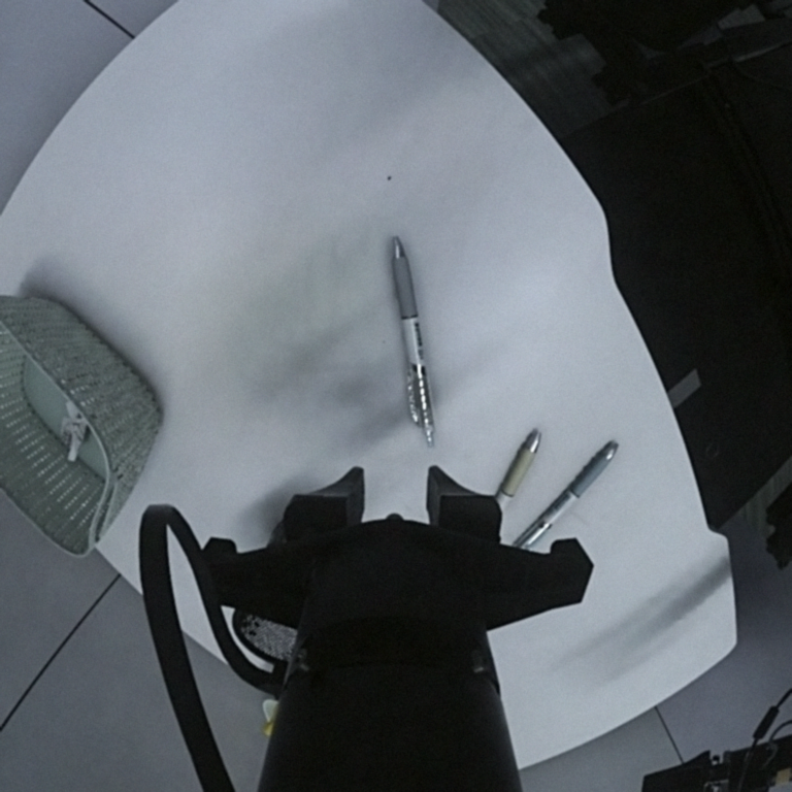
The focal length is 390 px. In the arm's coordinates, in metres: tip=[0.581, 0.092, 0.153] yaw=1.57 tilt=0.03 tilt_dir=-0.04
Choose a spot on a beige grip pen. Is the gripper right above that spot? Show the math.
Beige grip pen: pixel (510, 485)
Going straight down, the gripper lands at: (394, 431)
Gap right in the picture: about 0.090 m
Gap up in the picture: about -0.042 m
Picture right, in the arm's axes = (cos(yaw), sin(yaw)) = (cos(1.57), sin(1.57)) = (0.001, 1.000)
Picture up, in the arm's axes = (-sin(yaw), cos(yaw)) = (-1.000, 0.001)
Move = gap right * picture right + gap up * picture up = 0.090 * (0.001, 1.000) + (-0.042) * (-1.000, 0.001) = (0.042, 0.090) m
Goal = tip + move = (0.581, 0.092) + (0.042, 0.090) = (0.623, 0.182) m
Distance to move = sqrt(0.042^2 + 0.090^2) = 0.099 m
Lined up (within 0.02 m)? 0.099 >= 0.02, so no
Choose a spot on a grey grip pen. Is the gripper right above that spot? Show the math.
Grey grip pen: pixel (416, 337)
Going straight down, the gripper lands at: (394, 431)
Gap right in the picture: about 0.015 m
Gap up in the picture: about 0.070 m
Picture right, in the arm's axes = (cos(yaw), sin(yaw)) = (cos(1.57), sin(1.57)) = (0.001, 1.000)
Picture up, in the arm's axes = (-sin(yaw), cos(yaw)) = (-1.000, 0.001)
Move = gap right * picture right + gap up * picture up = 0.015 * (0.001, 1.000) + 0.070 * (-1.000, 0.001) = (-0.070, 0.015) m
Goal = tip + move = (0.581, 0.092) + (-0.070, 0.015) = (0.511, 0.107) m
Distance to move = sqrt((-0.070)^2 + 0.015^2) = 0.072 m
Lined up (within 0.02 m)? 0.072 >= 0.02, so no
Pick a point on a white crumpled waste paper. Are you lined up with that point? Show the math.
White crumpled waste paper: pixel (73, 424)
Going straight down, the gripper lands at: (394, 431)
Gap right in the picture: about -0.276 m
Gap up in the picture: about 0.011 m
Picture right, in the arm's axes = (cos(yaw), sin(yaw)) = (cos(1.57), sin(1.57)) = (0.001, 1.000)
Picture up, in the arm's axes = (-sin(yaw), cos(yaw)) = (-1.000, 0.001)
Move = gap right * picture right + gap up * picture up = -0.276 * (0.001, 1.000) + 0.011 * (-1.000, 0.001) = (-0.011, -0.276) m
Goal = tip + move = (0.581, 0.092) + (-0.011, -0.276) = (0.570, -0.184) m
Distance to move = sqrt((-0.011)^2 + (-0.276)^2) = 0.276 m
Lined up (within 0.02 m)? 0.276 >= 0.02, so no
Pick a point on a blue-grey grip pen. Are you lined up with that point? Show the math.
Blue-grey grip pen: pixel (600, 461)
Going straight down, the gripper lands at: (394, 431)
Gap right in the picture: about 0.167 m
Gap up in the picture: about -0.026 m
Picture right, in the arm's axes = (cos(yaw), sin(yaw)) = (cos(1.57), sin(1.57)) = (0.001, 1.000)
Picture up, in the arm's axes = (-sin(yaw), cos(yaw)) = (-1.000, 0.001)
Move = gap right * picture right + gap up * picture up = 0.167 * (0.001, 1.000) + (-0.026) * (-1.000, 0.001) = (0.026, 0.167) m
Goal = tip + move = (0.581, 0.092) + (0.026, 0.167) = (0.607, 0.259) m
Distance to move = sqrt(0.026^2 + 0.167^2) = 0.169 m
Lined up (within 0.02 m)? 0.169 >= 0.02, so no
